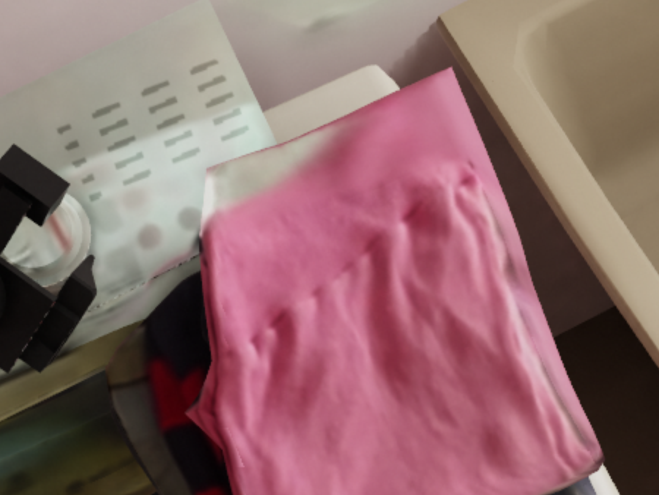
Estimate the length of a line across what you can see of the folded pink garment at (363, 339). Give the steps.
Actual size ≈ 22.9 cm
Opposite edges: (186, 414), (528, 271)
Apparent size = √((528 − 186)² + (414 − 271)²) = 371 px
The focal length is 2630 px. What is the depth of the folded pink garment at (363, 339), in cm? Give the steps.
Depth = focal length × actual size ÷ apparent size = 2630 × 22.9 ÷ 371 = 162.3 cm
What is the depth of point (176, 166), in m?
1.767
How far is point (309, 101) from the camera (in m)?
1.802
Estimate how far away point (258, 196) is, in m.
1.662
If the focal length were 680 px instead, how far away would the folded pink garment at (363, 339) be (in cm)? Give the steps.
Depth = focal length × actual size ÷ apparent size = 680 × 22.9 ÷ 371 = 42.0 cm
